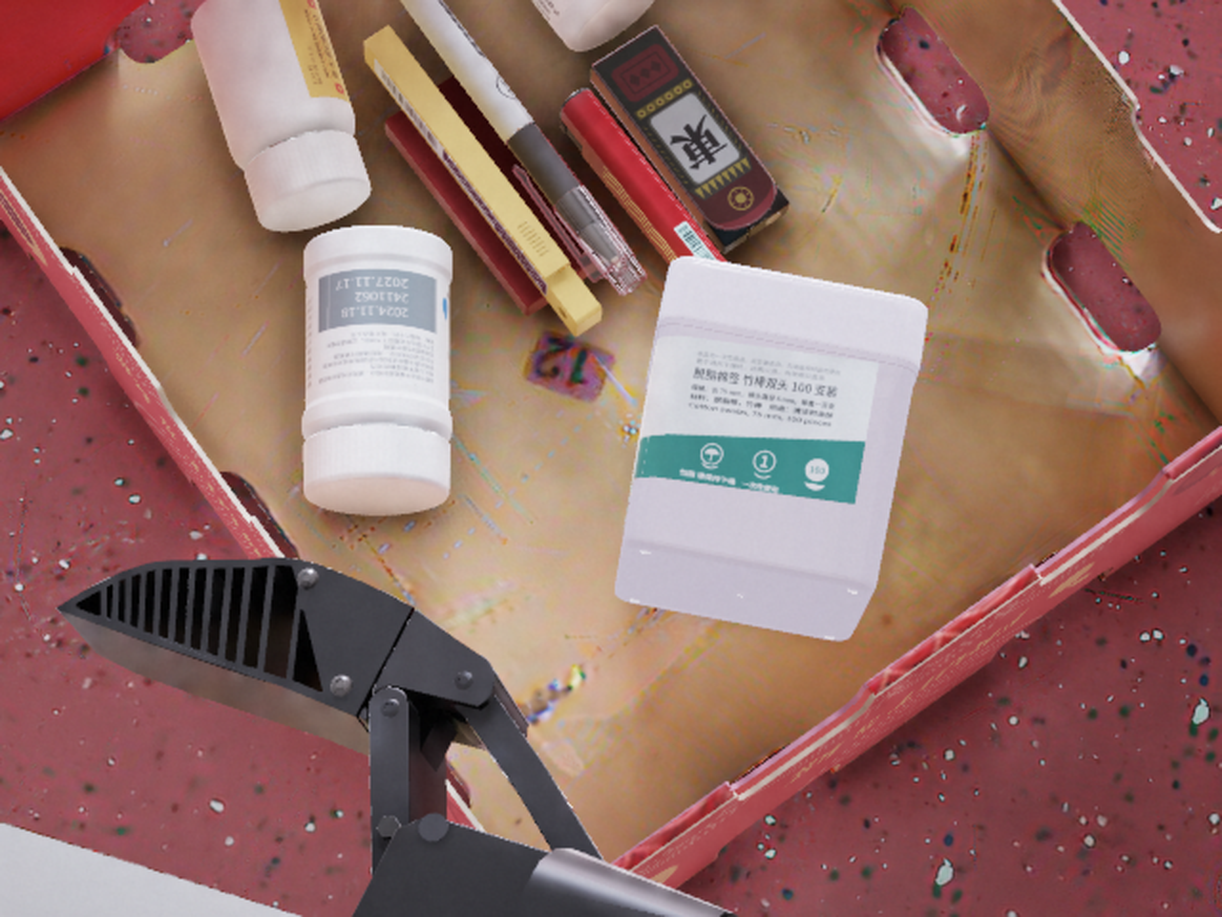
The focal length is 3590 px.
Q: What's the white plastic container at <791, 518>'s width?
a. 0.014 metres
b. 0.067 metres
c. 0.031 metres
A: b
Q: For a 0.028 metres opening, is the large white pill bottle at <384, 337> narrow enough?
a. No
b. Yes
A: a
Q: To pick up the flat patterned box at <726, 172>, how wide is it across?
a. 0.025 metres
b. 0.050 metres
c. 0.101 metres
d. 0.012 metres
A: a
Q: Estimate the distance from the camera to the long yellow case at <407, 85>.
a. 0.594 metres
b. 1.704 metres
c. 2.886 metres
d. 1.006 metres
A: d
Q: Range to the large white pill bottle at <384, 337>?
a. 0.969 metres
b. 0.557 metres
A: a
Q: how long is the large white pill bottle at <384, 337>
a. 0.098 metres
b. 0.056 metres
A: b
